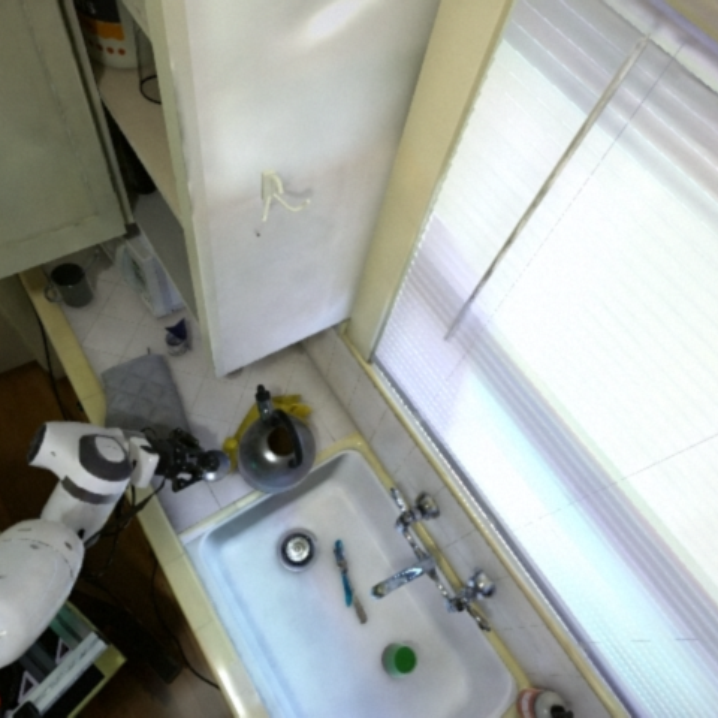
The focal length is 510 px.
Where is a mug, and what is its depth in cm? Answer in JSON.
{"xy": [84, 295], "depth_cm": 136.2}
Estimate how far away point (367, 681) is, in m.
1.266
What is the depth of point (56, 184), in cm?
95.4
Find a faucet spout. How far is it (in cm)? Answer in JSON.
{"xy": [398, 578], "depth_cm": 104.8}
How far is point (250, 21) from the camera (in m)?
0.490
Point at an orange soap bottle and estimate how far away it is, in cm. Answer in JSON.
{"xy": [543, 702], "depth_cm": 105.8}
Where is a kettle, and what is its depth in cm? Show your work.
Position in the image: (287, 450)
Opposite edges: (257, 490), (294, 415)
Apparent span = √((294 − 257)² + (490 − 415)²) = 84 px
Real span ≈ 19.9 cm
Depth = focal length × real span / apparent span = 510 × 19.9 / 84 = 120.8 cm
